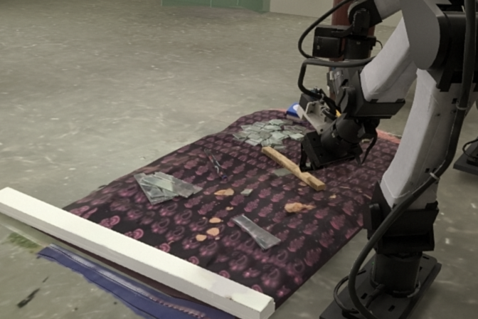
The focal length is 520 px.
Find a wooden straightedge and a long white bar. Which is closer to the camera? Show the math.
Wooden straightedge: at (277, 155), depth ≈ 116.2 cm
Long white bar: at (22, 206), depth ≈ 93.4 cm
Depths: 93.4 < 116.2
Answer: long white bar
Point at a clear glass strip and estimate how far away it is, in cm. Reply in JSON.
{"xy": [262, 236], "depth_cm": 88.6}
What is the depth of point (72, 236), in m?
0.859
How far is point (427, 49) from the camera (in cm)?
54.6
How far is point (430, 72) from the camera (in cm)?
56.9
